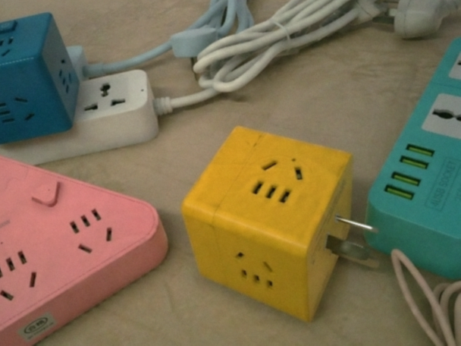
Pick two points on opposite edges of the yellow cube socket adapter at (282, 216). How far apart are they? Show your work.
Real size ≈ 8.1 cm
Edges: (197, 179), (374, 257)
Apparent size = √((374 − 197)² + (257 − 179)²) = 193 px
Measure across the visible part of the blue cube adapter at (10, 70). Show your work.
Real size ≈ 7.9 cm
Edges: (0, 22), (26, 139)
Apparent size = √((26 − 0)² + (139 − 22)²) = 120 px
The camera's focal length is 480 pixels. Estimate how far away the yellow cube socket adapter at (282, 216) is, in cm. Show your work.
Distance from the camera = focal length × real size / apparent size = 480 × 8.1 / 193 = 20.1 cm
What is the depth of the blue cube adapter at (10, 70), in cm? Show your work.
Distance from the camera = focal length × real size / apparent size = 480 × 7.9 / 120 = 31.6 cm
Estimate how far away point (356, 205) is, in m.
0.265
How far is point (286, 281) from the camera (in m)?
0.205
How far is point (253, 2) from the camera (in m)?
0.464
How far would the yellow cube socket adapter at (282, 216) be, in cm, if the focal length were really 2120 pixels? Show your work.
Distance from the camera = focal length × real size / apparent size = 2120 × 8.1 / 193 = 89.0 cm
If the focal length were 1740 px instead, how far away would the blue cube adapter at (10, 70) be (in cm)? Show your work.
Distance from the camera = focal length × real size / apparent size = 1740 × 7.9 / 120 = 114.5 cm
